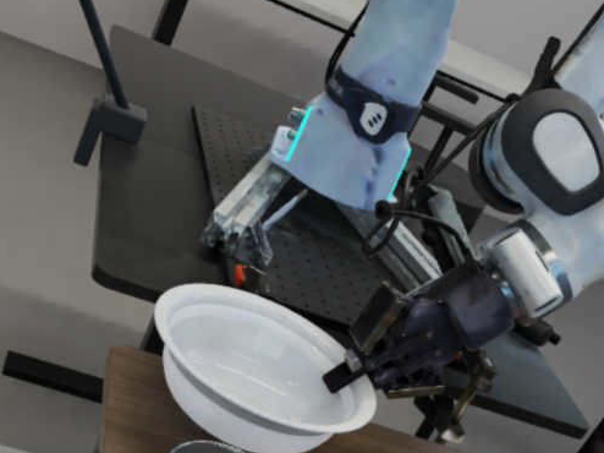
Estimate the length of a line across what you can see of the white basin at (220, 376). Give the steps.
Physical size ≈ 18.8 cm
Opposite edges: (155, 324), (360, 427)
Size in the image = √((360 - 155)² + (427 - 324)²) = 229 px
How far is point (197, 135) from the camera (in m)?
1.431
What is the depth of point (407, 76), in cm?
118.6
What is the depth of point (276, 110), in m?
1.772
